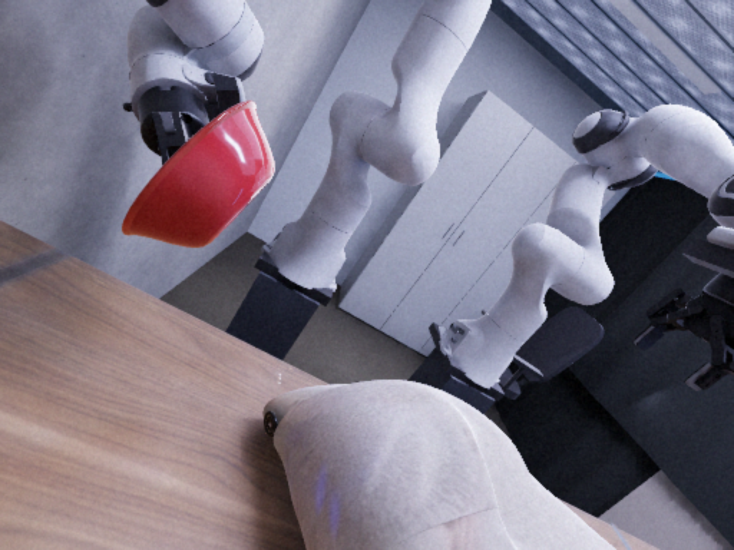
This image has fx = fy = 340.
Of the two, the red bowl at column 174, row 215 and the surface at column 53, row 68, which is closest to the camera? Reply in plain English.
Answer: Looks like the red bowl at column 174, row 215.
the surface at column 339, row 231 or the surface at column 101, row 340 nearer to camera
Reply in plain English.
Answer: The surface at column 101, row 340 is the nearer one.
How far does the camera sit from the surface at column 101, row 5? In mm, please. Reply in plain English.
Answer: Approximately 563 mm.
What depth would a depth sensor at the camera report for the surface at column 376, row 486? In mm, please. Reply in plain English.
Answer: That's 263 mm.
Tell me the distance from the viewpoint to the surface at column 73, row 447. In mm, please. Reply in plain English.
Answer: 278 mm or so.
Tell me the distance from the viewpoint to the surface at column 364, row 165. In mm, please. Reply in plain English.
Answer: Looks like 710 mm.
